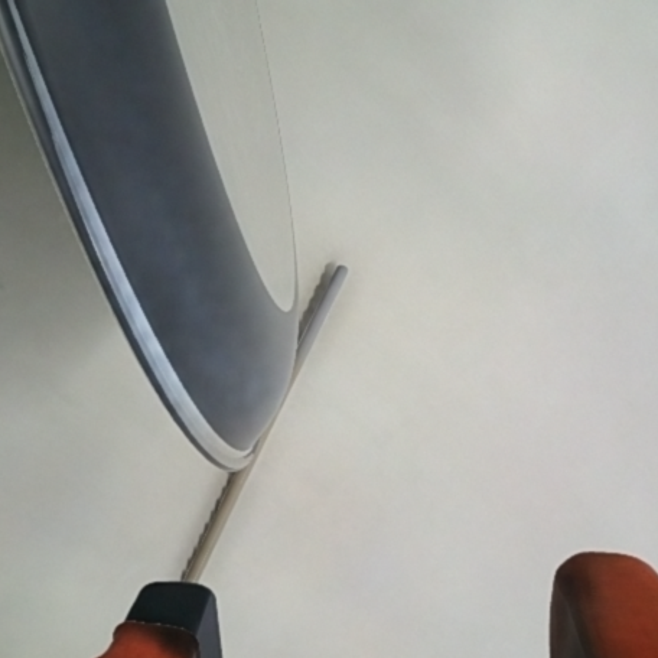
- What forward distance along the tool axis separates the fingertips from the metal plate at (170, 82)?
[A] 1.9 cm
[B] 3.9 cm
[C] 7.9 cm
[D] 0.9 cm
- C
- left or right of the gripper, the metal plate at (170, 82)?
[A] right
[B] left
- B
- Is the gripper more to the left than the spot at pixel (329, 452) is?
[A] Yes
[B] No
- B
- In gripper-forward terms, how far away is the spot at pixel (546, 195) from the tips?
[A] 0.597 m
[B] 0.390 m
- B
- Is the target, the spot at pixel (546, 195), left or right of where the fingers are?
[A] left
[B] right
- B
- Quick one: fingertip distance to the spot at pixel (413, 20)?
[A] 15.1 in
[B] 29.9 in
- A
